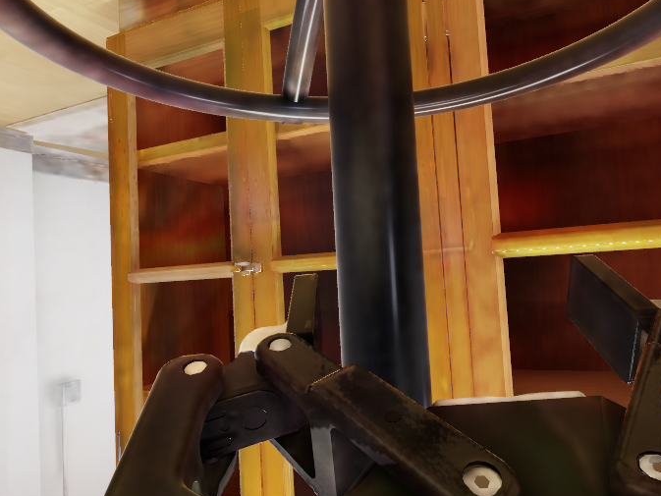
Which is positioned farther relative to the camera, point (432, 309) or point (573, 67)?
point (432, 309)

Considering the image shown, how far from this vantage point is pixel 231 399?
0.11 metres

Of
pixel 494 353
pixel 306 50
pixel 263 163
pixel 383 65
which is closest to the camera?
pixel 383 65

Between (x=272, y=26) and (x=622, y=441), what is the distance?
1209 millimetres

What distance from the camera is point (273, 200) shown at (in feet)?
3.72

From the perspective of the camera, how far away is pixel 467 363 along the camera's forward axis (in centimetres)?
92.9

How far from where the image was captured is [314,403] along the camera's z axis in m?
0.10

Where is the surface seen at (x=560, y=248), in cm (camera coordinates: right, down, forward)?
(38.8, 0.2, 85.7)

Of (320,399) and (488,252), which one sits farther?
(488,252)

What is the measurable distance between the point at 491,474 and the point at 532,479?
1.1cm

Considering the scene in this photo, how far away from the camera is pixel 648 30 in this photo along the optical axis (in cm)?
25.6

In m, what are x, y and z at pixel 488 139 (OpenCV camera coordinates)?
(0.288, -0.196, 0.923)

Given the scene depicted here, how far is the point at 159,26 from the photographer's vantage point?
51.18 inches

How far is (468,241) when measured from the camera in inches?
36.70

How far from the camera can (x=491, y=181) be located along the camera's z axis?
3.013ft

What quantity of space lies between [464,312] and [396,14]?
0.78 metres

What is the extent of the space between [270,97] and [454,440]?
0.32 metres

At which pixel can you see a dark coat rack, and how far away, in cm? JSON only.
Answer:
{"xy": [362, 201], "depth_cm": 20.7}
